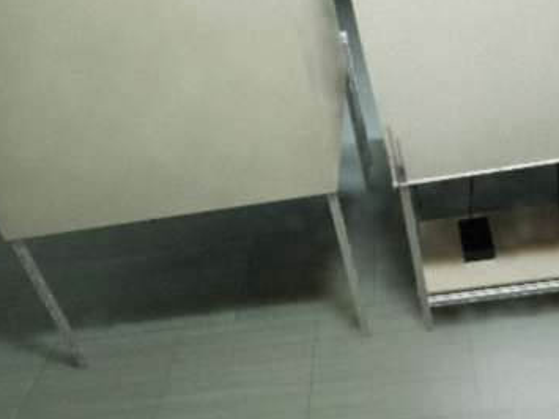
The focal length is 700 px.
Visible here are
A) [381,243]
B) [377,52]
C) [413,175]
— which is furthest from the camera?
[381,243]

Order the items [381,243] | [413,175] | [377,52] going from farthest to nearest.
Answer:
[381,243] > [413,175] > [377,52]

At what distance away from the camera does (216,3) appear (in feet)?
6.732

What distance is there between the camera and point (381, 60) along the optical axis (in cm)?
207.8

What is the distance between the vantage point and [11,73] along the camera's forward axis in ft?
7.429

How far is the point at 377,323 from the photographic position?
2.792 meters

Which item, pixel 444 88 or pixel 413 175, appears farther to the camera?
pixel 413 175

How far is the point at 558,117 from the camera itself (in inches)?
83.00

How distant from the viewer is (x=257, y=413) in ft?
8.452

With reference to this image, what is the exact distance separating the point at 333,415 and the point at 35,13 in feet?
5.344

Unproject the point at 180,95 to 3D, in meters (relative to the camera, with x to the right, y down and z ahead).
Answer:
(-0.309, -0.361, 2.236)

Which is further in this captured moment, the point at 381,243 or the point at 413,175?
the point at 381,243

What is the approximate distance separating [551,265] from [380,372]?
756mm

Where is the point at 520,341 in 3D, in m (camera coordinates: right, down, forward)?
(0.885, 0.482, 2.522)

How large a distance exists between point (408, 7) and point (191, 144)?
0.833m

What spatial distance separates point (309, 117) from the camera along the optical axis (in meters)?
2.224

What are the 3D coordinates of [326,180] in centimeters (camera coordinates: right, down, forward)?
(16.1, -9.9, 235.0)

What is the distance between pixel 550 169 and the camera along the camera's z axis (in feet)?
11.018

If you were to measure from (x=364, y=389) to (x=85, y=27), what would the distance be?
5.047ft

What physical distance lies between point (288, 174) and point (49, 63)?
82.3cm

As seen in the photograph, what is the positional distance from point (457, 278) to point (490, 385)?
42.7 centimetres

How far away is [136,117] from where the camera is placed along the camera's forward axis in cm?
230.0
